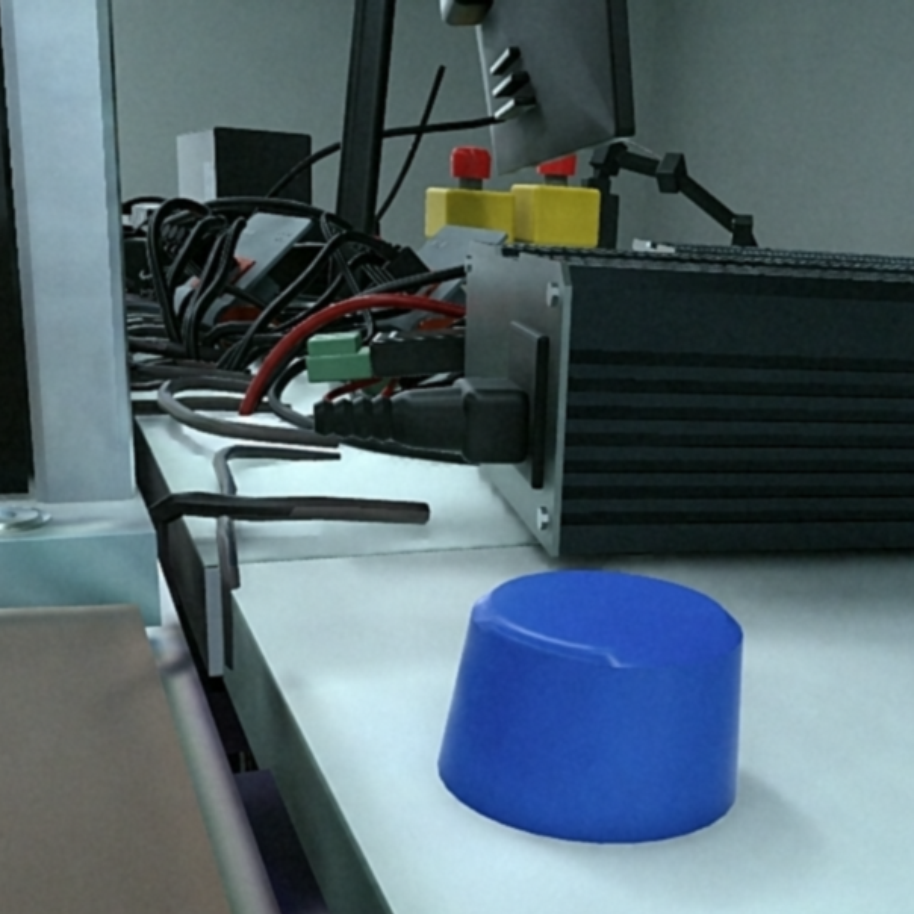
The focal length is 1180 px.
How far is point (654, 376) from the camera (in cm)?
23.8
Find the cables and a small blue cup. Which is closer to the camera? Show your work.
Cables: pixel (245, 353), depth ≈ 45.0 cm
Small blue cup: pixel (584, 755), depth ≈ 13.9 cm
Comparison: 13.9 < 45.0
Answer: small blue cup
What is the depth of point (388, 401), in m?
0.25
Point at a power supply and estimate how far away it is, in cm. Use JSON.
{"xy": [886, 425], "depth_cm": 25.6}
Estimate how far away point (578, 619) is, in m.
0.15
